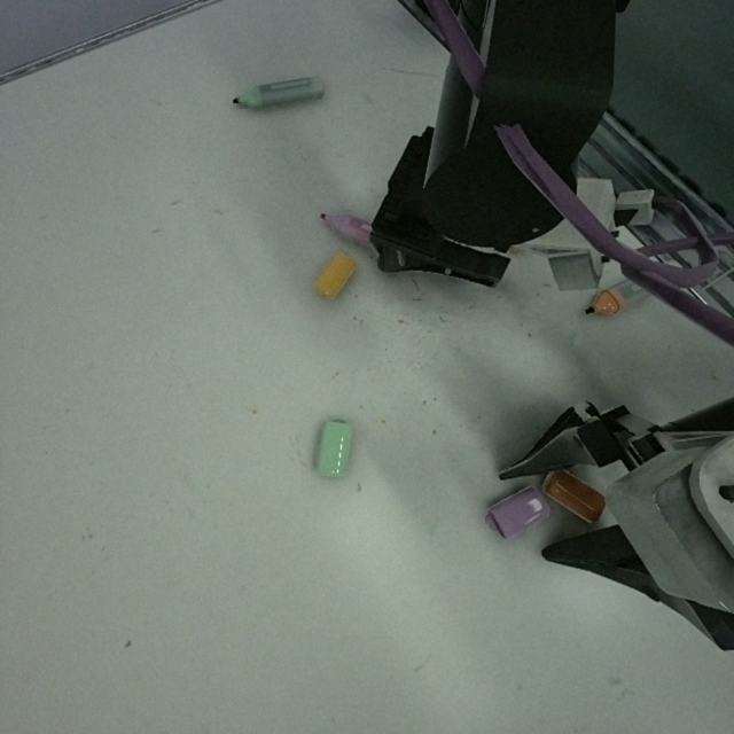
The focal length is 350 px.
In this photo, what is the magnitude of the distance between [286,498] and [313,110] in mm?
418

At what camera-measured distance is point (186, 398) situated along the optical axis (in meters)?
0.304

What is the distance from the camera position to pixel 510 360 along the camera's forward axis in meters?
0.313

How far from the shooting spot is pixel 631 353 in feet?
1.031

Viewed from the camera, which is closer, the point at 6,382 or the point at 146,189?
the point at 6,382

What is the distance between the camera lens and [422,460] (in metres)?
0.288

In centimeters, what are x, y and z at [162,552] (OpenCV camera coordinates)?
(-15.8, 14.3, 26.9)

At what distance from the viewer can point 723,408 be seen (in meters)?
0.180

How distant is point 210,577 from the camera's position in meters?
0.264

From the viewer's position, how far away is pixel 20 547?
27.0cm

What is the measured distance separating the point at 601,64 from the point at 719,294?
0.356 meters

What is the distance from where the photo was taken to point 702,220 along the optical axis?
0.354 m

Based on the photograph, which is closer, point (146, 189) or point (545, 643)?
point (545, 643)

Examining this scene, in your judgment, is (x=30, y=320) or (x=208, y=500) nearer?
(x=208, y=500)

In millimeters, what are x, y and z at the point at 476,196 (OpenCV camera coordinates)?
(42, -66, 135)

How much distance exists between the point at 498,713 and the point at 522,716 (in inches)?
0.64

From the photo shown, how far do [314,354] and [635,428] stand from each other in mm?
234
